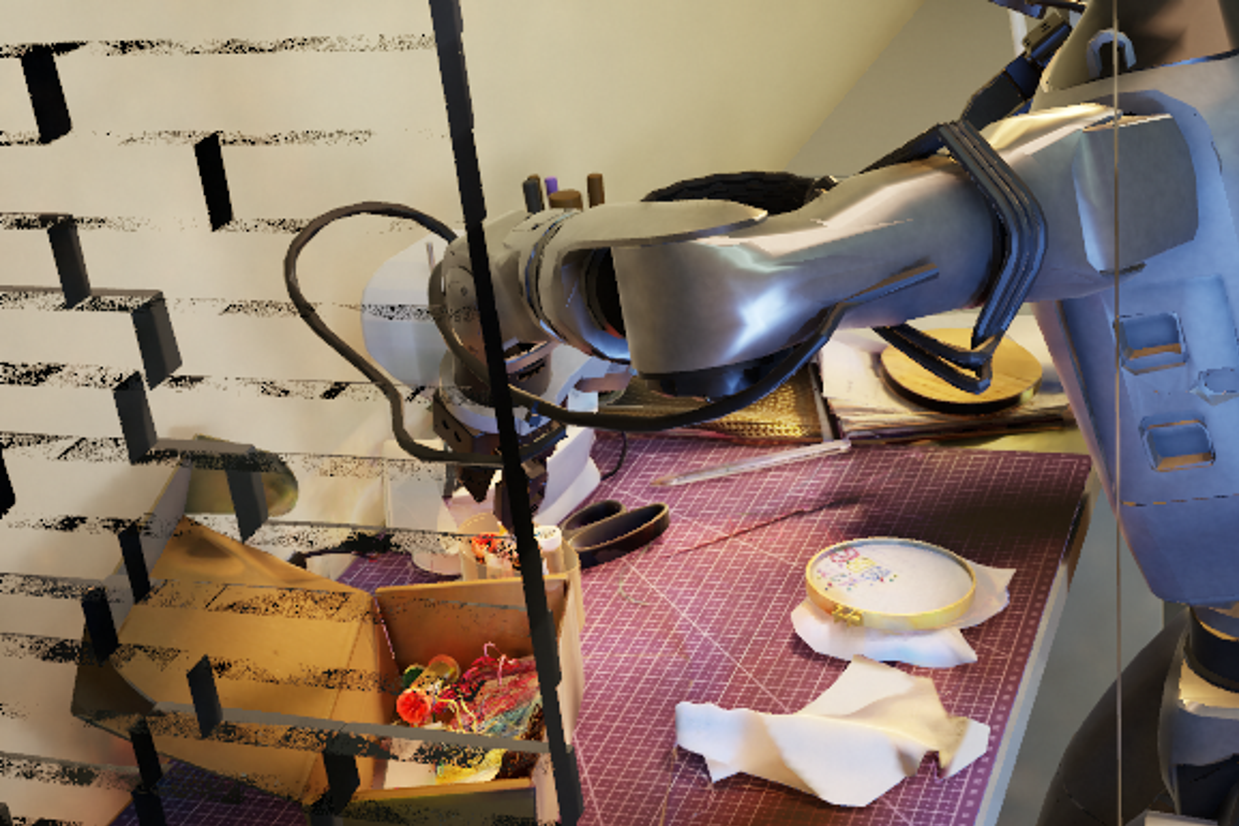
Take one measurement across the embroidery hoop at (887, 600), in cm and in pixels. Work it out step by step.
Physical size: about 11.3 cm
Edge pixels: (806, 593), (1000, 610)
Size in the image = sqrt((1000 - 806)^2 + (610 - 593)^2) = 195 px
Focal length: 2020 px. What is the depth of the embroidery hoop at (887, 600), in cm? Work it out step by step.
Depth = focal length * physical size / size in the image = 2020 * 11.3 / 195 = 117.1 cm
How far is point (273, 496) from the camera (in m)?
1.118
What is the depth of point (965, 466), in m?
1.351
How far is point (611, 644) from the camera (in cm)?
119.2
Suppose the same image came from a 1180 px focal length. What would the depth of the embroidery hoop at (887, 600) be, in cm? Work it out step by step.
Depth = focal length * physical size / size in the image = 1180 * 11.3 / 195 = 68.4 cm
